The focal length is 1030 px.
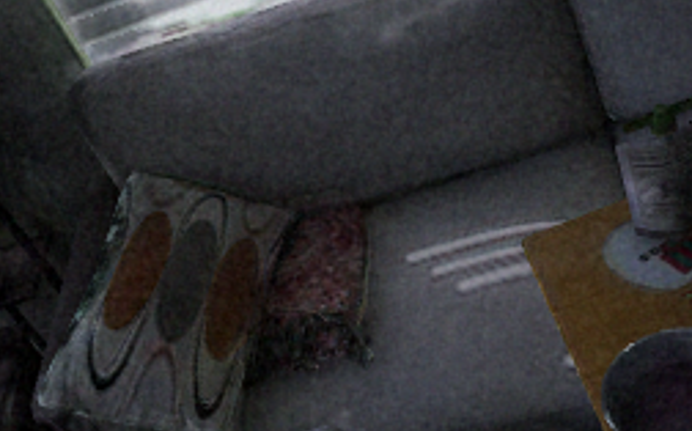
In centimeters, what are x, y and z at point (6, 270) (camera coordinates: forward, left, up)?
(222.2, 72.7, -11.8)

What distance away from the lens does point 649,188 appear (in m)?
0.850

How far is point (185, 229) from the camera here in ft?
5.673

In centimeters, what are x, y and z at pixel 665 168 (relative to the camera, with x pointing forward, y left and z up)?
(83.3, -26.0, 3.8)

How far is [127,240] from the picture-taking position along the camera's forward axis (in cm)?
171.6

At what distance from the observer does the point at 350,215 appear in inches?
72.53

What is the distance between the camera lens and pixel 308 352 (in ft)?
5.499

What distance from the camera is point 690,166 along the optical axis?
837 mm

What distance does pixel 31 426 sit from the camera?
1.785 m

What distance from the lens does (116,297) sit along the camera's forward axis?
5.342 ft
